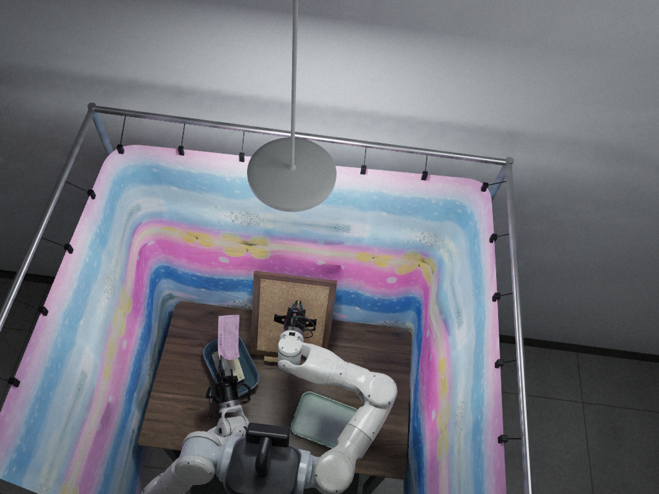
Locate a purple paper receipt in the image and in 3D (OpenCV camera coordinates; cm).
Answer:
[226, 329], at (-38.1, 30.7, 215.8)

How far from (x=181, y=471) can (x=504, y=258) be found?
158.1 centimetres

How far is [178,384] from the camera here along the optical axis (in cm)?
227.7

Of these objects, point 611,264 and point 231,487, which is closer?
point 231,487

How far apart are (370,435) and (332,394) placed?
0.555 meters

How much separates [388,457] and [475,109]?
51.28 inches

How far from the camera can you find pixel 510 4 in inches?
58.24

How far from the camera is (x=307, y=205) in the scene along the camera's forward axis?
1.231m

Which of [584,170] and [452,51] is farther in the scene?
[584,170]

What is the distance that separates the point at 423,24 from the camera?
1.558 metres

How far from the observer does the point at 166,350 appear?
7.686 feet

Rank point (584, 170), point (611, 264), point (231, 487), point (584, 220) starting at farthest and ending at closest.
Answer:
1. point (611, 264)
2. point (584, 220)
3. point (584, 170)
4. point (231, 487)

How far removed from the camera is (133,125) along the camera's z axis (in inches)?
80.48

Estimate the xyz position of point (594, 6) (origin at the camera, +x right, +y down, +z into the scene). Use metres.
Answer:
(0.665, -0.604, 1.460)

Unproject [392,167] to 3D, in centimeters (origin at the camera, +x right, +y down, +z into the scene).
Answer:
(22.5, -28.5, 208.4)

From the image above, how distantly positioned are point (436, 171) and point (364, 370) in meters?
0.753

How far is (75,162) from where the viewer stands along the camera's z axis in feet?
7.444

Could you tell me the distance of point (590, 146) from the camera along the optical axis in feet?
6.186
